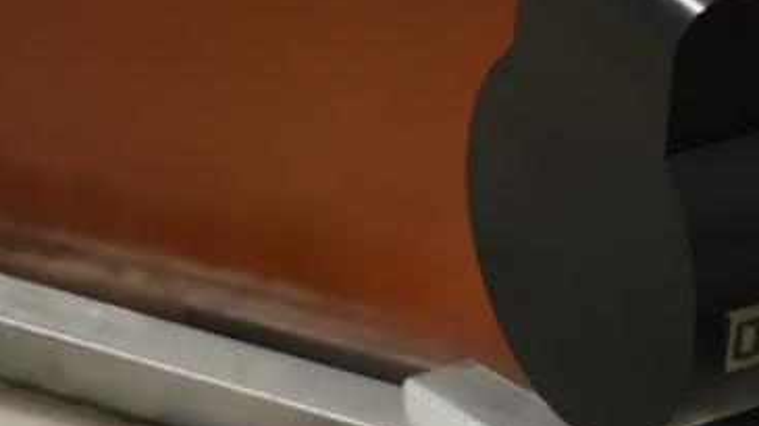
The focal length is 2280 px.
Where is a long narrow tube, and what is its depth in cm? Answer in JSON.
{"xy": [367, 414], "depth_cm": 76.0}
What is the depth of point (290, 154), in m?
0.767
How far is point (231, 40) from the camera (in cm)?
76.7
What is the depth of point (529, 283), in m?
0.320
